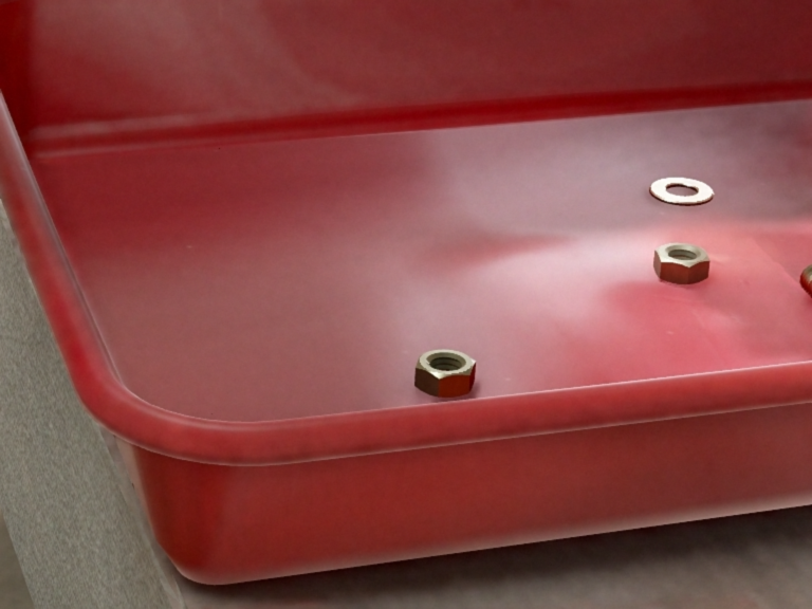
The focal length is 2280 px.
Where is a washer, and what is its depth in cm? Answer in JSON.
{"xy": [660, 187], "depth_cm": 59.6}
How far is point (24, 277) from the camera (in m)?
0.551
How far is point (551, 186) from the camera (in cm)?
59.8
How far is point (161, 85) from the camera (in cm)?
61.0
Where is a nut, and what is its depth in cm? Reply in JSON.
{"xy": [696, 269], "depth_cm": 54.5}
